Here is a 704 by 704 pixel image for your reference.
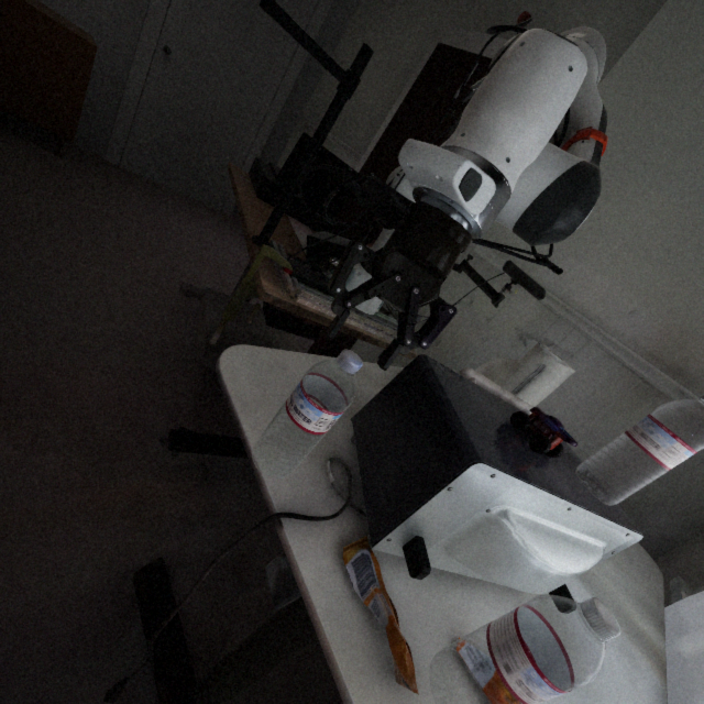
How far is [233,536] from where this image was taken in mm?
1117

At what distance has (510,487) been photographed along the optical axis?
37.8 cm

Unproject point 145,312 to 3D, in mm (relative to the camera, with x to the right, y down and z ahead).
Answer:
(-1014, -192, 1684)

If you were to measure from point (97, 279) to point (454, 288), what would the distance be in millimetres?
1907

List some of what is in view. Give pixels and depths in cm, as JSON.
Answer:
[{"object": "water bottle", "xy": [540, 656], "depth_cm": 29.0}, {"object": "orange snack bag", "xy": [372, 580], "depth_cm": 39.2}, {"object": "toy car", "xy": [546, 433], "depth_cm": 47.8}, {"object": "microwave", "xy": [421, 457], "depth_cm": 41.2}]

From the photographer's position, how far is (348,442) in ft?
1.931

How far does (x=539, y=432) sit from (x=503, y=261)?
1.628 meters

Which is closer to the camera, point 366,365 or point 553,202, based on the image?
point 553,202

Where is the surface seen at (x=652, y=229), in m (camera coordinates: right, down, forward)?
(1.310, -0.534, 1.491)

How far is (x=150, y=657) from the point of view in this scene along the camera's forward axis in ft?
1.813

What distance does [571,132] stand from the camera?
46.3cm

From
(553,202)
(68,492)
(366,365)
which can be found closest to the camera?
(553,202)

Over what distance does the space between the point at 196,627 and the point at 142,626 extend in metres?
0.129

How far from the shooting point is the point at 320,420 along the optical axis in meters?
0.387

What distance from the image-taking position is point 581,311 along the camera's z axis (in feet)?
5.358

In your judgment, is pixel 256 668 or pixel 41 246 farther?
pixel 41 246

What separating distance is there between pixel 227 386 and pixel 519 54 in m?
0.508

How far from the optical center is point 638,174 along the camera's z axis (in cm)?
154.5
